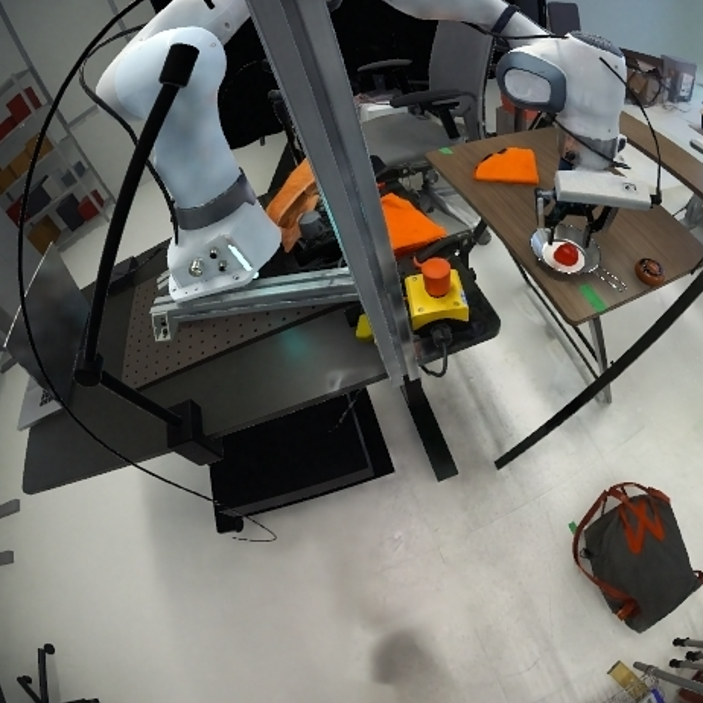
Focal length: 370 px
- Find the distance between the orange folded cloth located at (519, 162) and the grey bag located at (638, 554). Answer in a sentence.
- distance from the orange folded cloth located at (519, 162) to the grey bag located at (638, 554) is roughly 107.9 cm
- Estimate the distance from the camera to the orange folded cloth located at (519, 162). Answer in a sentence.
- The distance from the camera to the orange folded cloth located at (519, 162) is 76.5 cm.
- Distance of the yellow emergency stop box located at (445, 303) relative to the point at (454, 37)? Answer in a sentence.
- The actual distance between the point at (454, 37) and the yellow emergency stop box located at (445, 303) is close to 151.0 cm.
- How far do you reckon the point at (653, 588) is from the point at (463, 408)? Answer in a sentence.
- The vector from the point at (653, 588) to the point at (463, 408) has a length of 85.7 cm.
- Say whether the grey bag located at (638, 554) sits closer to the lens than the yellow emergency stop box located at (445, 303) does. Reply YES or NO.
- NO
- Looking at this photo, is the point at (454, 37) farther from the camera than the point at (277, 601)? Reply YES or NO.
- YES
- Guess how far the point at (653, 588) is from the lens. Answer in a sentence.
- The distance from the camera to the point at (653, 588) comes out to 61.1 cm.
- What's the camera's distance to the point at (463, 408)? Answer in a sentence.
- Seen from the camera, the point at (463, 408) lies at a depth of 122.7 cm.
